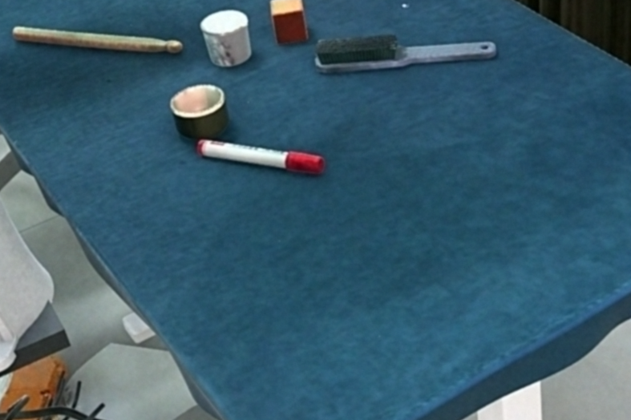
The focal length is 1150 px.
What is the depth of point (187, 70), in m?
1.368
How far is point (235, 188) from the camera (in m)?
1.171
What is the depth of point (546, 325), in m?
0.972
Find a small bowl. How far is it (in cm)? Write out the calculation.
Pixel: (206, 119)
Edges: (174, 119), (227, 106)
Span in the image = sqrt((227 - 174)^2 + (119 - 106)^2) = 55 px
True span ≈ 5.9 cm
Depth = focal length * true span / span in the image = 1150 * 5.9 / 55 = 123.4 cm
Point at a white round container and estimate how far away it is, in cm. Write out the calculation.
Pixel: (220, 55)
Edges: (208, 50), (250, 44)
Span in the image = sqrt((250 - 208)^2 + (50 - 44)^2) = 42 px
True span ≈ 4.9 cm
Depth = focal length * true span / span in the image = 1150 * 4.9 / 42 = 134.2 cm
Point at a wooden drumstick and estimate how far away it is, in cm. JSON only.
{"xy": [129, 42], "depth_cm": 140.8}
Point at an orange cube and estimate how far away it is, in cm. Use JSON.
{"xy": [285, 8], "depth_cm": 138.0}
